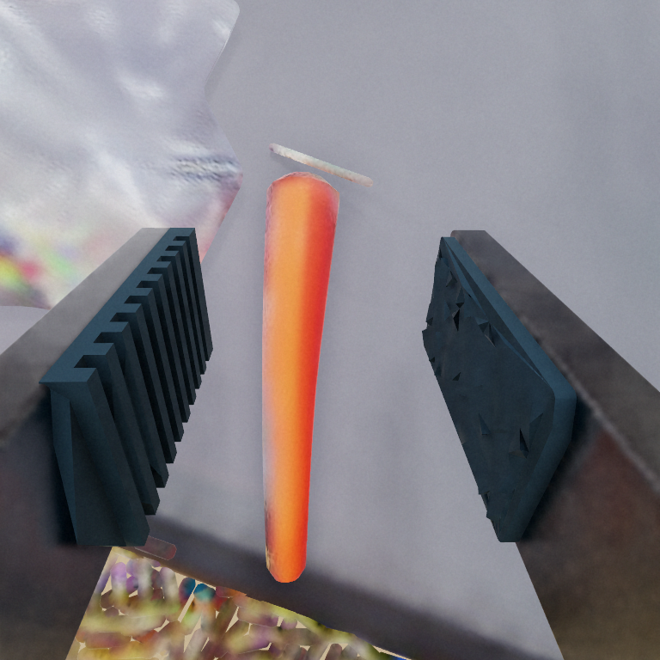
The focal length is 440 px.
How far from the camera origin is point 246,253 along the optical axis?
4.80 inches

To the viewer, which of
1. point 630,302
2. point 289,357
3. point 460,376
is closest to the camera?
point 460,376

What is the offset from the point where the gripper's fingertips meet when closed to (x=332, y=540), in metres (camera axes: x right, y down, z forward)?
(0.003, 0.059, 0.030)

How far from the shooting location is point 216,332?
0.384 feet

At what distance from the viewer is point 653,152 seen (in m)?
0.137

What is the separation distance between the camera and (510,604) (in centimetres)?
10.8

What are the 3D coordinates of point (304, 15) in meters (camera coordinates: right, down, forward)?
(-0.008, -0.100, 0.138)

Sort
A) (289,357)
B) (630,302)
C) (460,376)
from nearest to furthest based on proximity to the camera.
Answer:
(460,376), (289,357), (630,302)

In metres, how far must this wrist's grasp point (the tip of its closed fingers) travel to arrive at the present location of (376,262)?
0.050

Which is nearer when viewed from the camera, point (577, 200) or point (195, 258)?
point (195, 258)

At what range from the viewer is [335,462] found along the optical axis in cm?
11.2

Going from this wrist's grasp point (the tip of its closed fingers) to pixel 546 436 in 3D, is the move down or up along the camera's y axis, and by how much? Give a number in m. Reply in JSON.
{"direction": "down", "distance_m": 0.016}

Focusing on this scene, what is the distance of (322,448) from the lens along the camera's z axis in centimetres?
11.3

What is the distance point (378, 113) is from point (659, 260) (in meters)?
0.095

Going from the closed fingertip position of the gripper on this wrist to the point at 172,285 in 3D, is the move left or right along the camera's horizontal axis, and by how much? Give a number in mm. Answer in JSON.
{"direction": "left", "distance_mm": 19}

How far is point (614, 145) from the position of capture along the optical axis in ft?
0.447

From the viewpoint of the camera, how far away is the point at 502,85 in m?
0.138

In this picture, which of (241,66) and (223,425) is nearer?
(223,425)

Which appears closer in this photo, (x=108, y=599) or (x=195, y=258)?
(x=195, y=258)

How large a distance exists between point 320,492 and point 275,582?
0.023 m

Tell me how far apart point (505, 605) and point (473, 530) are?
0.061 ft

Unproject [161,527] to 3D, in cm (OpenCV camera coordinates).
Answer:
(-4.2, 4.9, 10.7)

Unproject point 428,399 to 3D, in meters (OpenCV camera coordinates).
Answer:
(0.026, 0.019, 0.117)

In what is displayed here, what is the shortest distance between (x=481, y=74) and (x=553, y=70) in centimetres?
2.4

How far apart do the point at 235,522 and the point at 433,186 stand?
0.107 meters

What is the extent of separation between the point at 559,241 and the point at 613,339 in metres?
0.032

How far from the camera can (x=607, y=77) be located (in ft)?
0.464
